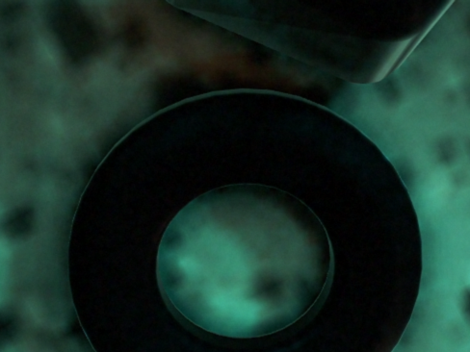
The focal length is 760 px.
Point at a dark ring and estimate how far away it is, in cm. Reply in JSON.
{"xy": [360, 323], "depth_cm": 12.7}
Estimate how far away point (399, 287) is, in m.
0.125
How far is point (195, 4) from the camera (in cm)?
10.7
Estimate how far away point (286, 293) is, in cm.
13.7
